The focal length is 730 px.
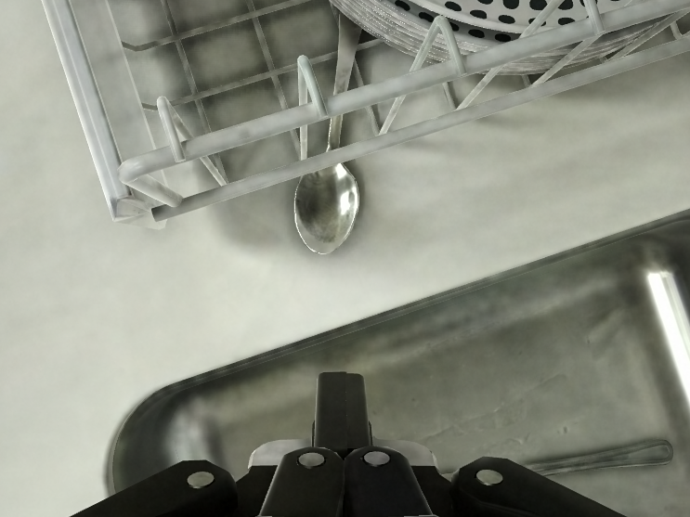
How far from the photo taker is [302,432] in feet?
1.774

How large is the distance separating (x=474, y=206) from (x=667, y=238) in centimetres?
19.2

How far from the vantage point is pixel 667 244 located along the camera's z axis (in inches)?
21.13

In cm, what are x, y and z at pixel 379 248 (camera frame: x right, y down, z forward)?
(1.9, -0.6, 41.3)

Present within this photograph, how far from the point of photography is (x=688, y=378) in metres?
0.560

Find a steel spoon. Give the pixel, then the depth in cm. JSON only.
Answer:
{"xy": [328, 219], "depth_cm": 40.9}

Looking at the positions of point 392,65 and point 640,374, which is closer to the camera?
point 392,65

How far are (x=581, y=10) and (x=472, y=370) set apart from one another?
298 mm

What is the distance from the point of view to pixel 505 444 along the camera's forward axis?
1.826 feet

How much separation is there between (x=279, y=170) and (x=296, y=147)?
9.7cm

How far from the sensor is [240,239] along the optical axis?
408 millimetres

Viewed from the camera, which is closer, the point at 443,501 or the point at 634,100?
the point at 443,501

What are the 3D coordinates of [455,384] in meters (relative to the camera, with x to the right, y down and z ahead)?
(0.083, 0.095, 0.553)

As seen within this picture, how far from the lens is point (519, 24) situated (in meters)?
0.325

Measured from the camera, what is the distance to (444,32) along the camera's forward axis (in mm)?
223

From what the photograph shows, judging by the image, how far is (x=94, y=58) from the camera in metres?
0.288

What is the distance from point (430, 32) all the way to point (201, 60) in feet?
0.682

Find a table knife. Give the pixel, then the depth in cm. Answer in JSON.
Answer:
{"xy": [629, 454], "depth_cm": 55.8}

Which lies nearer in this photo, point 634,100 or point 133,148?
point 133,148
